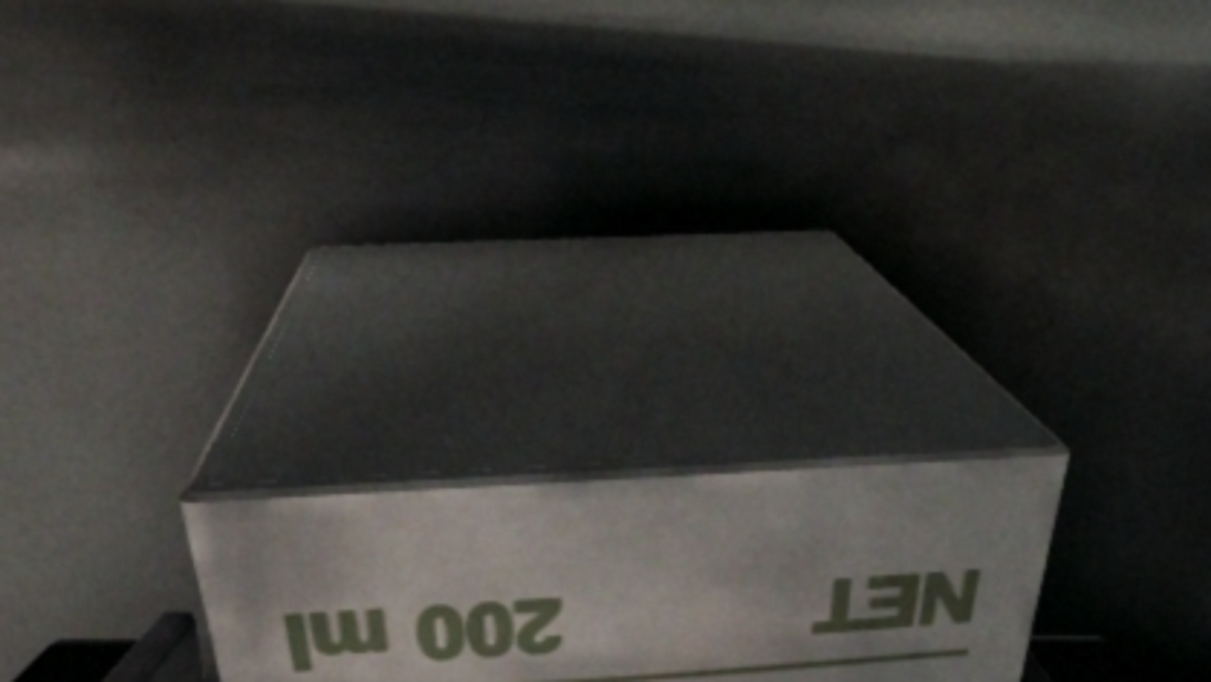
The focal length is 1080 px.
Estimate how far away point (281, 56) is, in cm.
6.2
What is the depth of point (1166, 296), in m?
0.066
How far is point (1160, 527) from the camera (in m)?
0.067
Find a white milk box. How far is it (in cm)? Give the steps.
Pixel: (726, 547)
Edges: (217, 671), (1022, 671)
Size in the image = 1022 - 217 = 805 px
Real size ≈ 3.7 cm
Depth = focal length * real size / size in the image = 1080 * 3.7 / 805 = 5.0 cm
